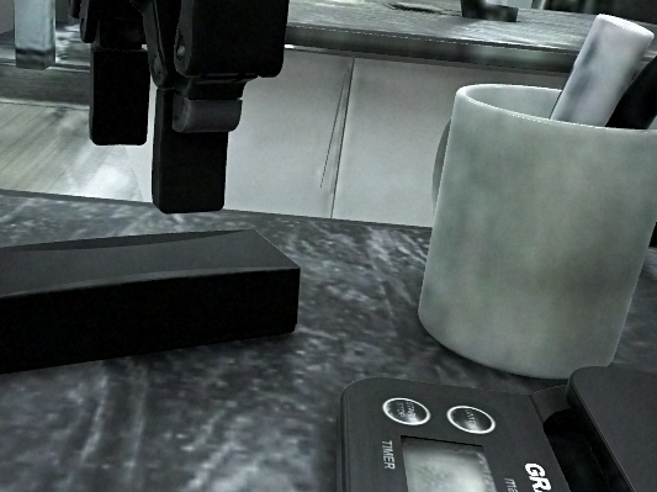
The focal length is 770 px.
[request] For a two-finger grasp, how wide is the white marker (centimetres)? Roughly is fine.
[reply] roughly 2 centimeters
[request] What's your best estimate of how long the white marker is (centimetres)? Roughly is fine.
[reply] roughly 4 centimeters
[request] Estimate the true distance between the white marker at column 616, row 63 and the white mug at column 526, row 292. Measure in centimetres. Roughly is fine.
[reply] roughly 8 centimeters
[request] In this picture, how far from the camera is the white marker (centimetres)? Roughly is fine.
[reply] roughly 24 centimeters
